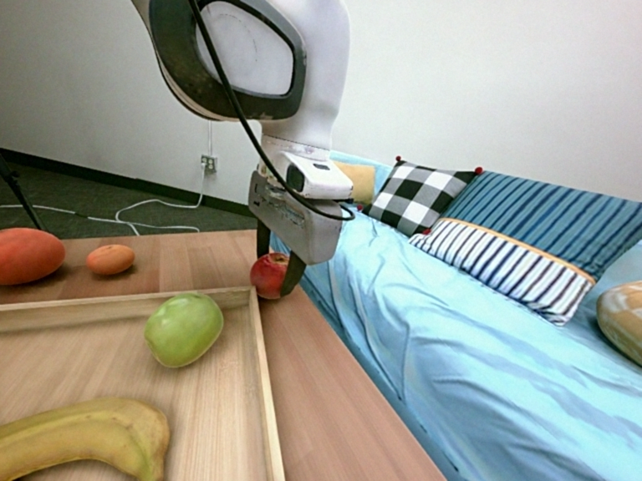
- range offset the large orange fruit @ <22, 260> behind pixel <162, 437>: 0.09 meters
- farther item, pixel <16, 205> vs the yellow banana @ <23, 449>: pixel <16, 205>
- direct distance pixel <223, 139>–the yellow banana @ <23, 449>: 1.82 meters
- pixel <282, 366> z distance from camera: 0.25 meters
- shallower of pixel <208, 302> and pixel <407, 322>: pixel <208, 302>
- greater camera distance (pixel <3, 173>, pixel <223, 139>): pixel <223, 139>
